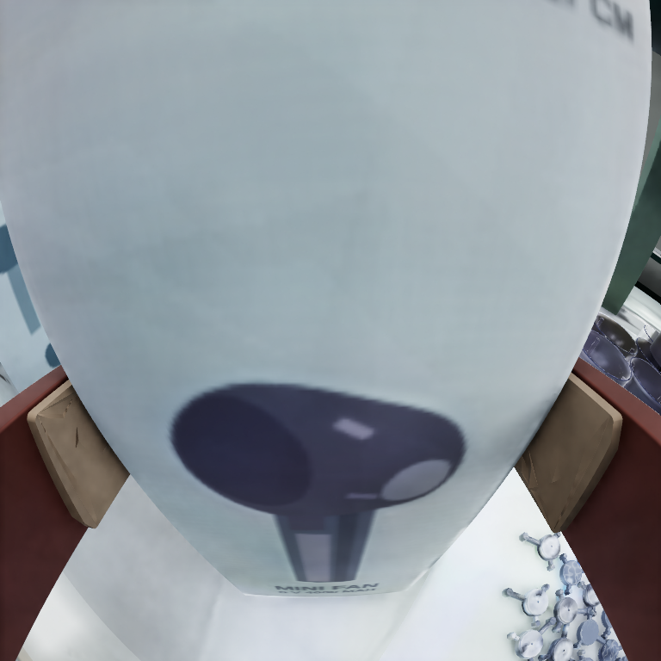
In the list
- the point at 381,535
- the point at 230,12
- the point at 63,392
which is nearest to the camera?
the point at 230,12

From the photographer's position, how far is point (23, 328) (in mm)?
101

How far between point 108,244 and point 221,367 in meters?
0.017

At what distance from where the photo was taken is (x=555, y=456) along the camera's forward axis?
0.133ft

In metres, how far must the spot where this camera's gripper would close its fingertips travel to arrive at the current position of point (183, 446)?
0.034

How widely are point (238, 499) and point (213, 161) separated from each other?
0.052m

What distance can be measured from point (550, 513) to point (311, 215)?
53mm

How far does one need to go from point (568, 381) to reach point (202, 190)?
0.051 m

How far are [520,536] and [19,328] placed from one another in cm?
28.8

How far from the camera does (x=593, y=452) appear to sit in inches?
1.28

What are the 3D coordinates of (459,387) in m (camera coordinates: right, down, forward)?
(0.015, 0.007, 0.038)

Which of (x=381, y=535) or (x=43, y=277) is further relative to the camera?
(x=381, y=535)

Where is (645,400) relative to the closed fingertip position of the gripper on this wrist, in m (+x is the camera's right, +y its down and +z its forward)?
(0.357, 0.071, 0.186)

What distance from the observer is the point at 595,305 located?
32mm

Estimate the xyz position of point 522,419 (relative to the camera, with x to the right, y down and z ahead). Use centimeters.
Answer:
(2.8, 1.3, 4.3)

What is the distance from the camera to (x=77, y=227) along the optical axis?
0.025 m

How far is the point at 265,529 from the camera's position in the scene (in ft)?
0.198

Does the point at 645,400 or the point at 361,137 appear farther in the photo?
the point at 645,400

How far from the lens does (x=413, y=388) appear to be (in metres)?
0.038

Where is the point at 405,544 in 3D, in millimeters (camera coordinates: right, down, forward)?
(18, 52, 70)

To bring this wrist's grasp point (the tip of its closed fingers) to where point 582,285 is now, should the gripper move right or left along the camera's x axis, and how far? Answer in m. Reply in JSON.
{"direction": "right", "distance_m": 0.030}

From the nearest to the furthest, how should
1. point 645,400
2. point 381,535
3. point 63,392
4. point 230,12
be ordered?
point 230,12 < point 63,392 < point 381,535 < point 645,400

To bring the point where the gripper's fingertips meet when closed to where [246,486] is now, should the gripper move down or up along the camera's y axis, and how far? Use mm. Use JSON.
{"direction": "down", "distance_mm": 17}

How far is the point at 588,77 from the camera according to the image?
1.8cm

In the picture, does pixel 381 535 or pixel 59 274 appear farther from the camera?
pixel 381 535

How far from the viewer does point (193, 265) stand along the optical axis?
0.028 m

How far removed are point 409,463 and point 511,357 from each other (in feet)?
0.073
